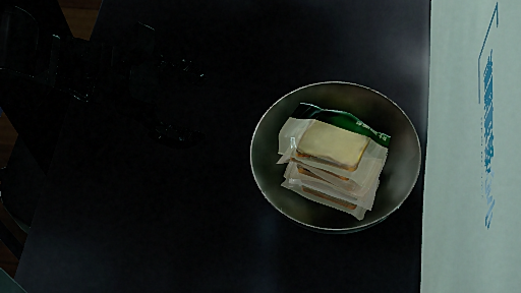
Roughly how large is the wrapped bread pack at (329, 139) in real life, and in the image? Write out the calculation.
Real size ≈ 17.4 cm
Edges: (286, 122), (383, 161)
Size in the image = √((383 - 286)² + (161 - 122)²) = 105 px
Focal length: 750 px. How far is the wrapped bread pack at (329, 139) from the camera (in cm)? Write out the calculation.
Distance from the camera = focal length × real size / size in the image = 750 × 17.4 / 105 = 124.3 cm
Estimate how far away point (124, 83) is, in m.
1.134
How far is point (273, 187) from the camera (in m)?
1.310
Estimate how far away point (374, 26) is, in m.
1.552
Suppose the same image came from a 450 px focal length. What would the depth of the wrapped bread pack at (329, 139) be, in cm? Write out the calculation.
Distance from the camera = focal length × real size / size in the image = 450 × 17.4 / 105 = 74.6 cm
